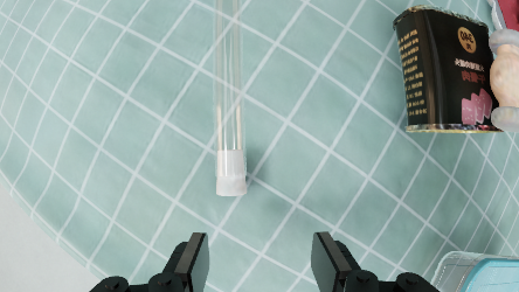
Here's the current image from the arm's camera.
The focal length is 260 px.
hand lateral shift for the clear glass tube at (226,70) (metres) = left 0.020
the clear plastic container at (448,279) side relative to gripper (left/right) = right
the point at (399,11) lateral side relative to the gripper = right
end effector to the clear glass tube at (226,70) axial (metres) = 0.047
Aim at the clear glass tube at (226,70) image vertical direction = up
